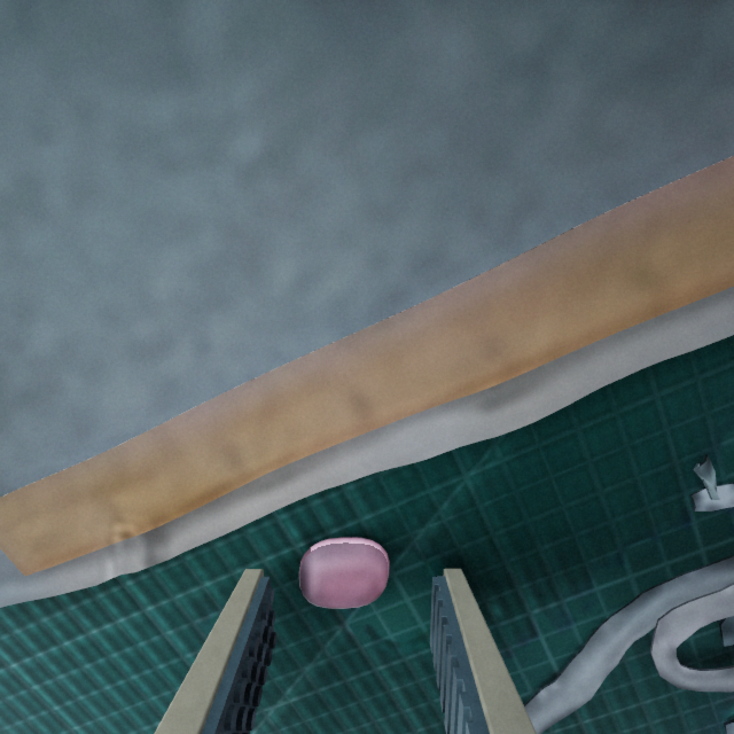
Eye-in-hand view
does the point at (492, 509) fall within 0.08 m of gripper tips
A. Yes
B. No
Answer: A.
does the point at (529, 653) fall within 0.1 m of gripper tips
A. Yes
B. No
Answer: A.
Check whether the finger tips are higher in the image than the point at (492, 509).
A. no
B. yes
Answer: A.
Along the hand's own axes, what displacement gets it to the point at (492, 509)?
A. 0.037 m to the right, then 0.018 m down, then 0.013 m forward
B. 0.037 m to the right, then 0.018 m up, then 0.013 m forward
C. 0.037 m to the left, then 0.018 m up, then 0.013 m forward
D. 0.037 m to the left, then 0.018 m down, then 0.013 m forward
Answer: B.
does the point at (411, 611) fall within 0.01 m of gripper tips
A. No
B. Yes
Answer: A.
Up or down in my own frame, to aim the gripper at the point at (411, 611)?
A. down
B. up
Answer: A.
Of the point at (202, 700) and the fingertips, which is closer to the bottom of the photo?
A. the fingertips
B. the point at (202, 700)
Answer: B.
